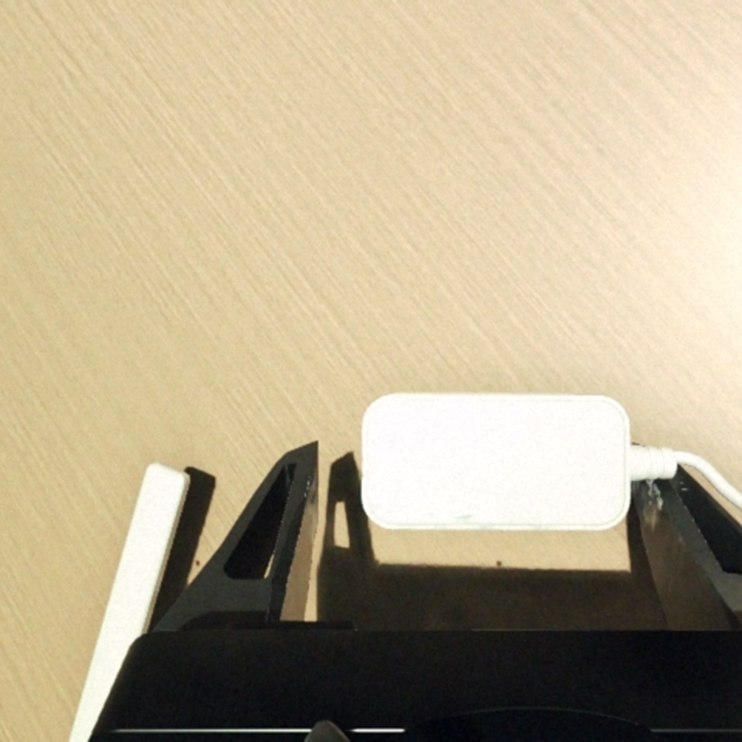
What would you say the width of the white adapter at (483, 479) is?

2.8 cm

Give an estimate of the overall length of the white adapter at (483, 479).

6.7 cm

Estimate how far from the lens the white adapter at (483, 479) is.

15.0 cm

